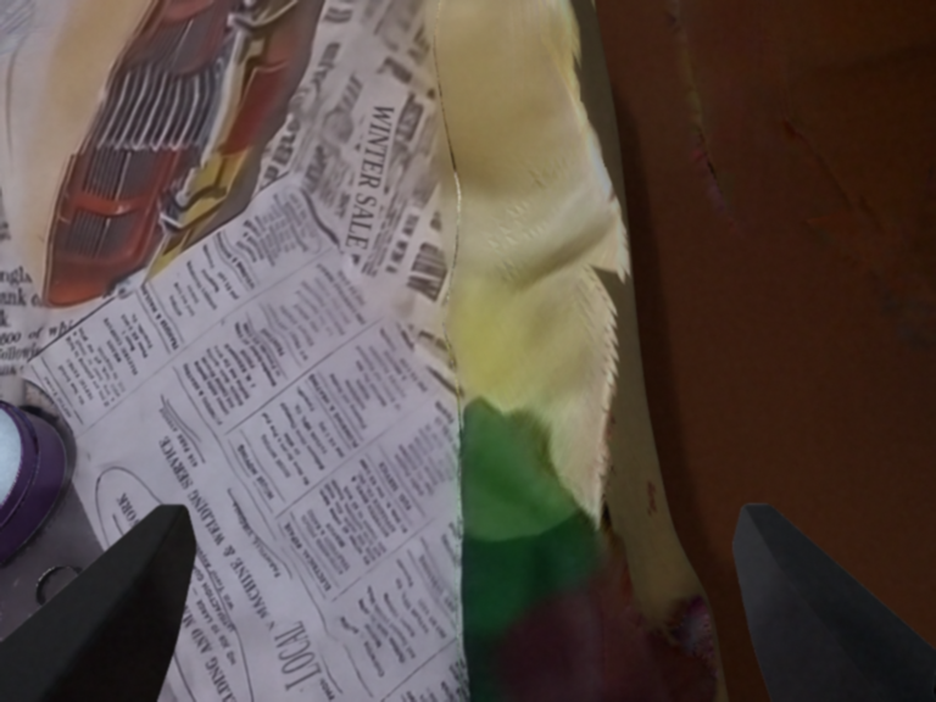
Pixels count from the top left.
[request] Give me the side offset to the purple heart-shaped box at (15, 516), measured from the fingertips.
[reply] left 20.6 centimeters
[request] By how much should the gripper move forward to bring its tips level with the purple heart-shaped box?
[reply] 17.4 centimeters
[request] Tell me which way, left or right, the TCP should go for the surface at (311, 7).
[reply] left
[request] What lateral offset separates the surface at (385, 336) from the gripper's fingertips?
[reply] left 4.1 centimeters
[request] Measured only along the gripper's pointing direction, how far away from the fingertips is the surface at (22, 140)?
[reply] 32.5 centimeters
